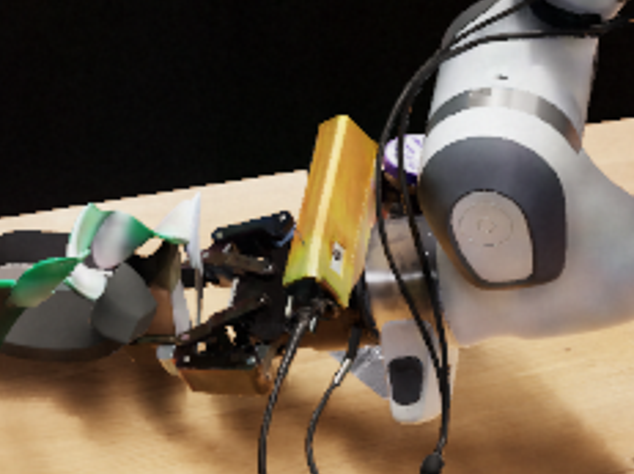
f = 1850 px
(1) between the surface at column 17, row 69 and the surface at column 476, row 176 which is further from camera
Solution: the surface at column 17, row 69
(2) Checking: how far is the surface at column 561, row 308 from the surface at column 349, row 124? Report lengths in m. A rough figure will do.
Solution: approximately 0.2 m
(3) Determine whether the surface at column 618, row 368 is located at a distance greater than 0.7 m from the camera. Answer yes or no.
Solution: yes
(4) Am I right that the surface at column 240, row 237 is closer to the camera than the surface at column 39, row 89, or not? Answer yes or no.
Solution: yes
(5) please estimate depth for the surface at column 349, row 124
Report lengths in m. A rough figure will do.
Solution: approximately 1.2 m
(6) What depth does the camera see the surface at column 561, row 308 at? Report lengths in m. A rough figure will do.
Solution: approximately 1.1 m
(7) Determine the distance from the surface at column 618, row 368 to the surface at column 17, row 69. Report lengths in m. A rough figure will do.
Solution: approximately 0.6 m
